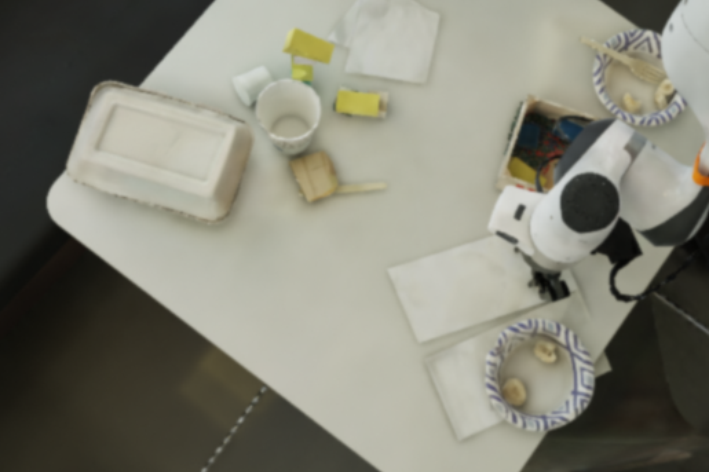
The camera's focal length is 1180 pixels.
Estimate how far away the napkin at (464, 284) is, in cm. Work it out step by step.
Physical size ≈ 11.3 cm
Opposite edges: (453, 247), (477, 323)
Size in the image = sqrt((477 - 453)^2 + (323 - 247)^2) = 80 px
Distance from the camera = focal length * physical size / size in the image = 1180 * 11.3 / 80 = 166.7 cm
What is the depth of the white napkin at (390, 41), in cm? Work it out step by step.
Physical size ≈ 14.8 cm
Opposite edges: (345, 16), (430, 64)
Size in the image = sqrt((430 - 345)^2 + (64 - 16)^2) = 98 px
Distance from the camera = focal length * physical size / size in the image = 1180 * 14.8 / 98 = 178.2 cm
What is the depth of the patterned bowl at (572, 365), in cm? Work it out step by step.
Physical size ≈ 15.3 cm
Opposite edges: (540, 319), (540, 431)
Size in the image = 431 - 319 = 112 px
Distance from the camera = focal length * physical size / size in the image = 1180 * 15.3 / 112 = 161.2 cm
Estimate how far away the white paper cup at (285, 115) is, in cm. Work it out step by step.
Physical size ≈ 9.6 cm
Opposite edges: (272, 142), (302, 82)
Size in the image = sqrt((302 - 272)^2 + (142 - 82)^2) = 67 px
Distance from the camera = focal length * physical size / size in the image = 1180 * 9.6 / 67 = 169.1 cm
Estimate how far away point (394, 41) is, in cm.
176.4
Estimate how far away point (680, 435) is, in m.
1.803
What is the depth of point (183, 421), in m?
2.312
